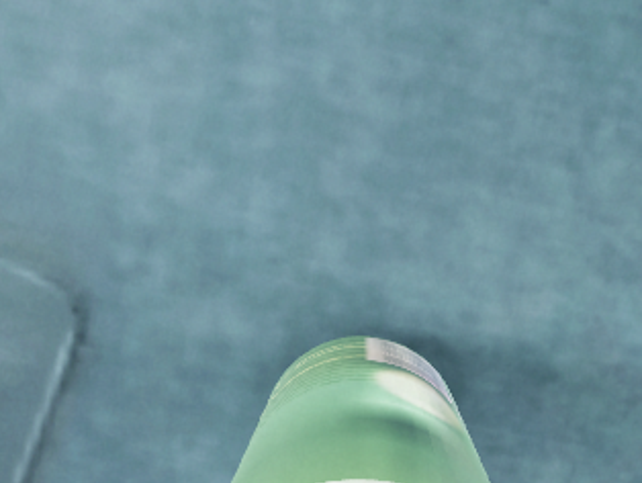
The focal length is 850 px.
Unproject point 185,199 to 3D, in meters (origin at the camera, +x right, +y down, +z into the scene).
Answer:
(-0.042, -0.012, 0.270)

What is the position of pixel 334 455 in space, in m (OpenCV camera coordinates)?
(0.002, 0.035, 0.133)

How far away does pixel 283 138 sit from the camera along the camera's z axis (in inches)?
10.55

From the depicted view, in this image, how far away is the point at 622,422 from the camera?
26.4 cm

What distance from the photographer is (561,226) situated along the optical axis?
0.264m

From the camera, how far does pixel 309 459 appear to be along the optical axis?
134 mm

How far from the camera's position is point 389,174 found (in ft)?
0.874

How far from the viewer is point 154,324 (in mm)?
271

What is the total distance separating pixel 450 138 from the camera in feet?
0.870

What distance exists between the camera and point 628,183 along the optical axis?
10.33 inches

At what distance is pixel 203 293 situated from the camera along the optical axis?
27.0 centimetres

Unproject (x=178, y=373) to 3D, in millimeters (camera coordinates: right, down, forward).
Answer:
(-46, 43, 271)
